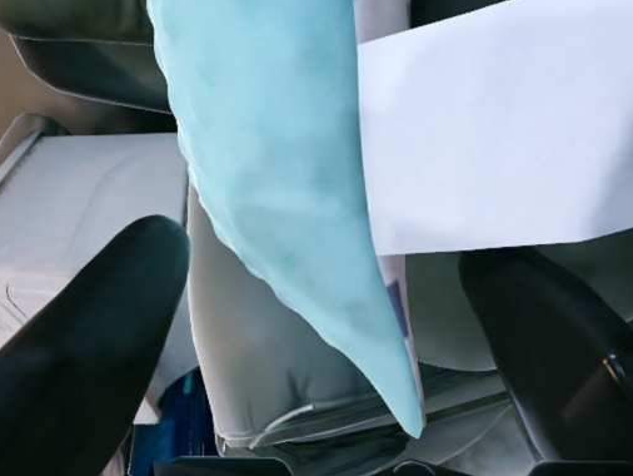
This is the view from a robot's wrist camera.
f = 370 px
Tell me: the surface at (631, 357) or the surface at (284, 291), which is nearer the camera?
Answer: the surface at (631, 357)
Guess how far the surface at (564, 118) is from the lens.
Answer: 6.5 cm
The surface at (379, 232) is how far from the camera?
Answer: 8.6 cm
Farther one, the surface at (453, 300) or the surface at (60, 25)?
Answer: the surface at (60, 25)
